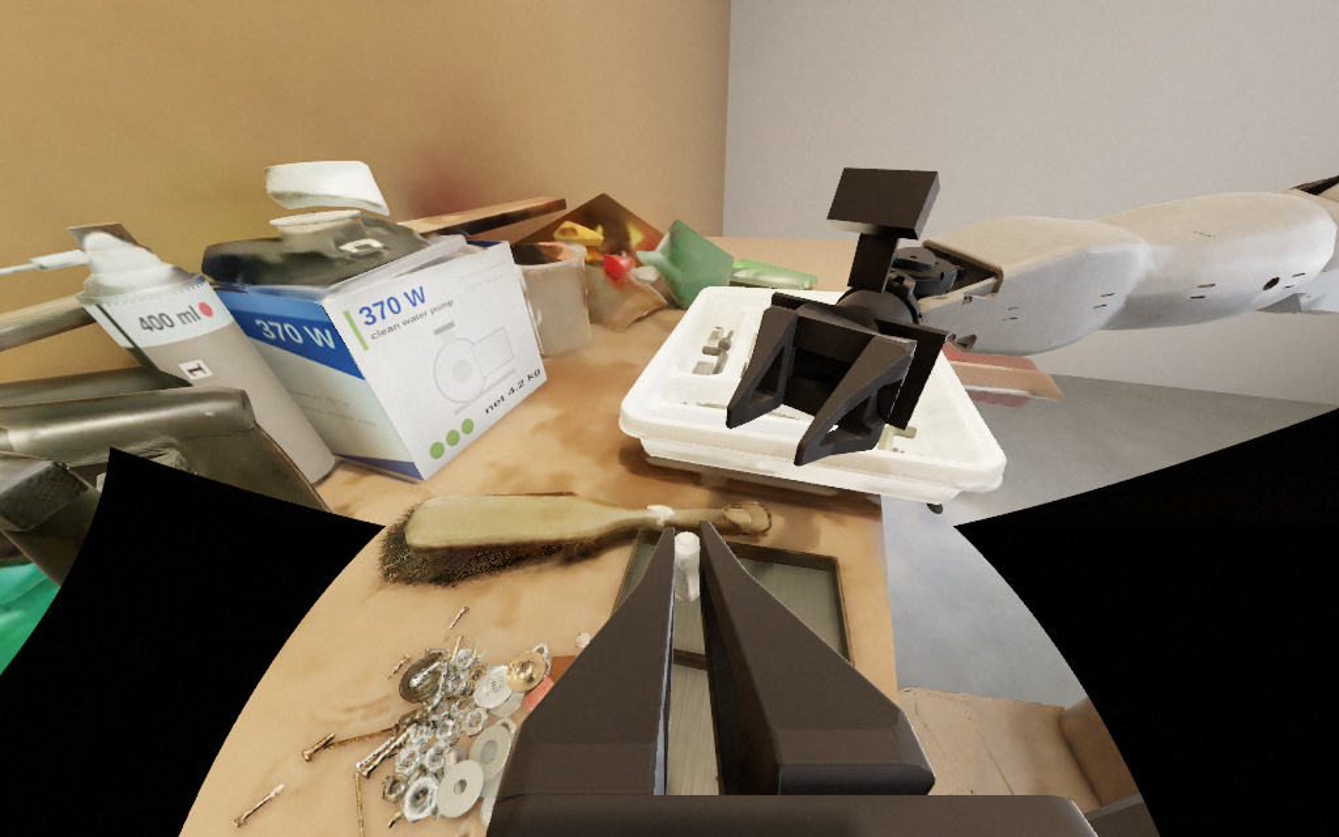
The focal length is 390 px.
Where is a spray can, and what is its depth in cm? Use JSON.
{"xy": [166, 331], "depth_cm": 28.7}
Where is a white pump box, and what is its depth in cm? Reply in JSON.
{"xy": [352, 339], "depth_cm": 30.4}
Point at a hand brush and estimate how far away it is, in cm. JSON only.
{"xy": [532, 529], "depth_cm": 28.7}
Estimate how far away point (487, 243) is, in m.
0.445
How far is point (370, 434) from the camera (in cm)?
37.1
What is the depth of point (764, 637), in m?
0.066
